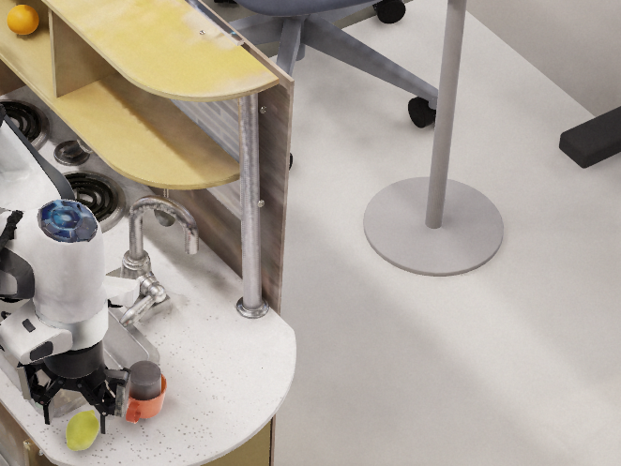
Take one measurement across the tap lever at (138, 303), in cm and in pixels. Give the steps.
Actual span ≈ 7.3 cm
Endpoints: (119, 321), (160, 284)
Span in the image = √((160 - 119)² + (321 - 284)²) = 55 px
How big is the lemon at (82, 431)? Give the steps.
Actual span ≈ 4.6 cm
Endpoints: (80, 412), (84, 448)
Span in the image = √((84 - 80)² + (448 - 412)²) = 36 px
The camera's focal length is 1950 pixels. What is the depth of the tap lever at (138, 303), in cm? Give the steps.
Depth = focal length · actual span / span in the image = 1950 · 7.3 / 55 = 258.8 cm
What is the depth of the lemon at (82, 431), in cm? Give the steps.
Depth = focal length · actual span / span in the image = 1950 · 4.6 / 36 = 249.2 cm
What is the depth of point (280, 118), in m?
2.450
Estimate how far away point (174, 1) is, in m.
2.504
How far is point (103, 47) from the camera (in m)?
2.428
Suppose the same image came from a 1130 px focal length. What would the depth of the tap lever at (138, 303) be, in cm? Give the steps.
Depth = focal length · actual span / span in the image = 1130 · 7.3 / 55 = 150.0 cm
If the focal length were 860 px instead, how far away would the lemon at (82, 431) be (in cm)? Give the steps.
Depth = focal length · actual span / span in the image = 860 · 4.6 / 36 = 109.9 cm
